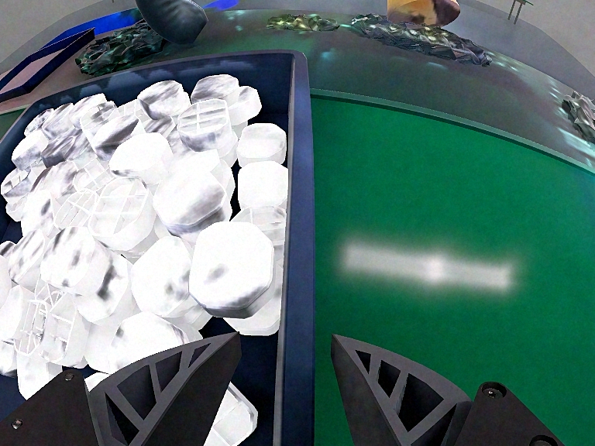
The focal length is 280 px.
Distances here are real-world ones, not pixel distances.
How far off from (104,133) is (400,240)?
0.829ft

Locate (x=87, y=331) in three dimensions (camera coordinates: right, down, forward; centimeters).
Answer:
(-13.1, 6.7, 13.2)

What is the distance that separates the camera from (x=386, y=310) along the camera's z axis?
0.572 feet

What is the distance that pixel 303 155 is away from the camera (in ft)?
0.468

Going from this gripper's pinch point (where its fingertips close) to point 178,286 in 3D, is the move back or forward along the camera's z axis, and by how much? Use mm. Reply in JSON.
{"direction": "forward", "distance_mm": 30}

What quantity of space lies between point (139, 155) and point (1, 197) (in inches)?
8.86

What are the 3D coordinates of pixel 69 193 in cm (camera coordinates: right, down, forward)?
(-19.5, -2.5, 18.4)

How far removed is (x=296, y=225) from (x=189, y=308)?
80mm

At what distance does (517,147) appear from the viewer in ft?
0.889

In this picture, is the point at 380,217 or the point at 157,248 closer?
the point at 157,248

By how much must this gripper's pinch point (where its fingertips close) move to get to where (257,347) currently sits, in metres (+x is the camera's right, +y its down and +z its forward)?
(-0.018, 0.018, 0.047)

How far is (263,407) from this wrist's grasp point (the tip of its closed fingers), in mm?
57

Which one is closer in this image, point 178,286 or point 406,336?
point 178,286

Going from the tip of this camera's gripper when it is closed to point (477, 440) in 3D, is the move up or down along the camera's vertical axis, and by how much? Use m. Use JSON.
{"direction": "up", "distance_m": 0.018}

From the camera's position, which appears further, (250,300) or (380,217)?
(380,217)

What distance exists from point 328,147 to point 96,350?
248 mm

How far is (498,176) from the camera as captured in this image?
242 mm

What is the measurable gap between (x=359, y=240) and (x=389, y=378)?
139mm

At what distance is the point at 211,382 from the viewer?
0.073m

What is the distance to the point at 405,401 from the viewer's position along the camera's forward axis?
0.207ft

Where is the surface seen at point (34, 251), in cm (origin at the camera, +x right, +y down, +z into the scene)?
(-19.4, 2.1, 14.2)

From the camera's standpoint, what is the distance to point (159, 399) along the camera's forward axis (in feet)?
0.165

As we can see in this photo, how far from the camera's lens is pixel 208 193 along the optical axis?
0.485ft

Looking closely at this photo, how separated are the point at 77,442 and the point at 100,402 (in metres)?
0.022

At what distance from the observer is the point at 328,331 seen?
0.168 metres
